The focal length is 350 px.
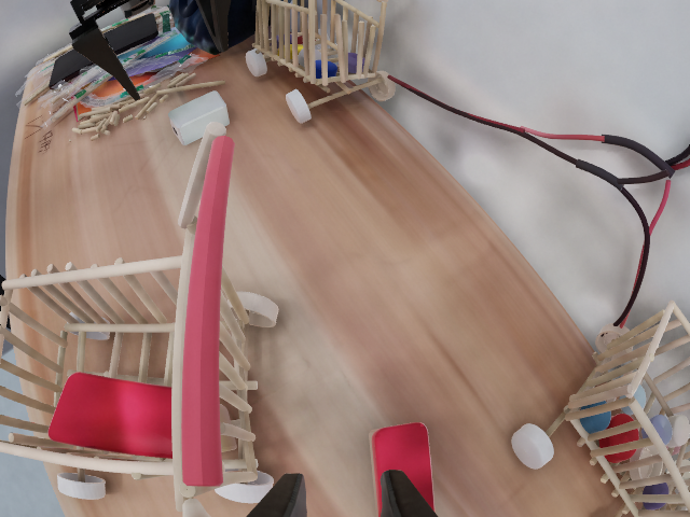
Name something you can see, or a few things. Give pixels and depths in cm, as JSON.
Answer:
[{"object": "black phone", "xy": [123, 37], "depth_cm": 35.7}, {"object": "stick cart", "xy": [204, 451], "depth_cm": 3.3}, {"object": "wrapper", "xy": [94, 99], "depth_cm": 29.9}, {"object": "white box", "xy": [204, 112], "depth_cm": 26.9}]

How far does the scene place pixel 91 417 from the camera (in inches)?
4.35

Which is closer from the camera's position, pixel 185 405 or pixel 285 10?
pixel 185 405

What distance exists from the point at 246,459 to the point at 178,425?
0.276 feet

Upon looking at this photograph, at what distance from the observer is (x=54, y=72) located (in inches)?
12.54

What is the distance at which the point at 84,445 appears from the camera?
10.5cm

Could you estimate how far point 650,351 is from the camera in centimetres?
12.7

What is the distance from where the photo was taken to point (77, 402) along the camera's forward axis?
0.112 meters

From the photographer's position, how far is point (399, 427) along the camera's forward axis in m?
0.155

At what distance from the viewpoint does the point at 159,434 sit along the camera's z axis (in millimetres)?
113

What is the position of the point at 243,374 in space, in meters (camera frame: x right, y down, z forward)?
(-0.050, 0.057, 0.160)

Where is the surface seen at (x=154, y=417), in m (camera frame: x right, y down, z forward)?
(-0.076, 0.064, 0.116)

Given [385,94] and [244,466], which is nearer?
[244,466]

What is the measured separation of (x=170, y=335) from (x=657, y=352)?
0.307 metres

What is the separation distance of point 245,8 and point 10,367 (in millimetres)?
376

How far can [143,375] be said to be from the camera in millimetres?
161

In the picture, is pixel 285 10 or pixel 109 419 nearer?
pixel 109 419

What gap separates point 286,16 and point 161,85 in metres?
0.168
